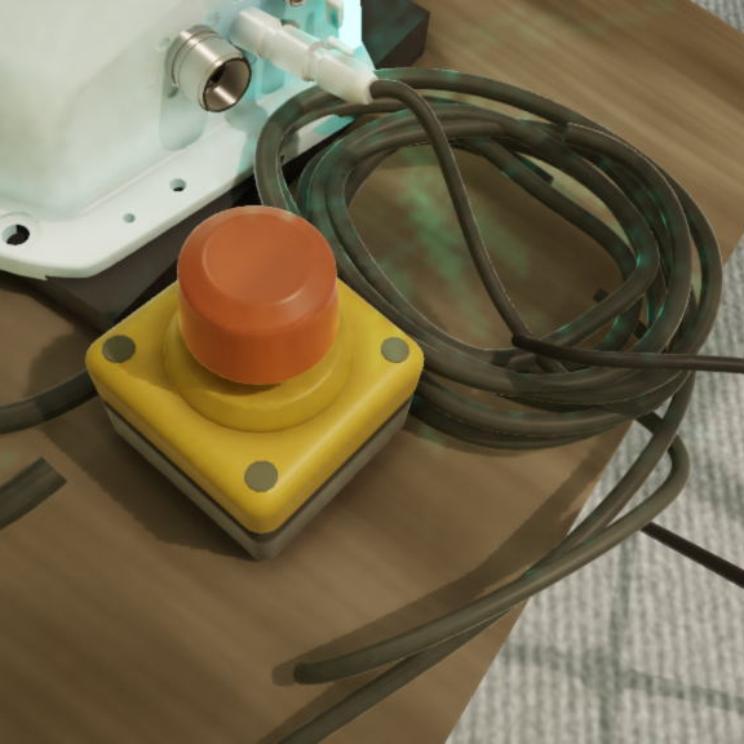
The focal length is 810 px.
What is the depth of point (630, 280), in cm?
31.0
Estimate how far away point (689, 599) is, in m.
0.904
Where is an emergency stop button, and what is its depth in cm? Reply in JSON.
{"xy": [239, 326], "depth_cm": 19.4}
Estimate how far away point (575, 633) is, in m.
0.864
